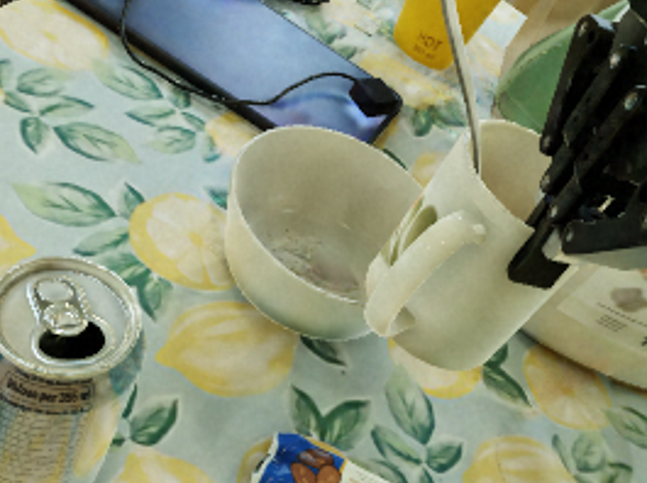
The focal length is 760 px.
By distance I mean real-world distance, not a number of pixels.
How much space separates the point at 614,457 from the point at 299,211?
11.23 inches

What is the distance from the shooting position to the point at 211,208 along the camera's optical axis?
0.527 m

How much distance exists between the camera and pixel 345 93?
25.93 inches

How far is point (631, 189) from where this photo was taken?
0.912 feet

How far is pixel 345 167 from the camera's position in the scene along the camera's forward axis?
0.536 m

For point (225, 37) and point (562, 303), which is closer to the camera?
point (562, 303)

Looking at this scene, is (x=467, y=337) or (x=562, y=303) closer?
(x=467, y=337)

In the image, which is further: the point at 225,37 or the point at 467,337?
the point at 225,37

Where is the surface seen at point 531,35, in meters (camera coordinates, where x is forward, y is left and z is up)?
(0.789, -0.217, 0.213)

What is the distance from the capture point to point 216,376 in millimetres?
442

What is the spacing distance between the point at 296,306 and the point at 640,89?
24.4cm

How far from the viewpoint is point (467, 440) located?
1.576ft

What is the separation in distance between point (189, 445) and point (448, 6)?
0.257m

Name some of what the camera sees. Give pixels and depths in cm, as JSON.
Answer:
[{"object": "drink can", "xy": [30, 432], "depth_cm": 29.1}]

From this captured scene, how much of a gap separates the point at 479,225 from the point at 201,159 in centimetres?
27.9

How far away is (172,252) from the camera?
1.606 ft

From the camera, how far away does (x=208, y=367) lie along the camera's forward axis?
445mm

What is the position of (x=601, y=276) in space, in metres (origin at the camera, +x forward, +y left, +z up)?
(0.499, -0.189, -0.024)
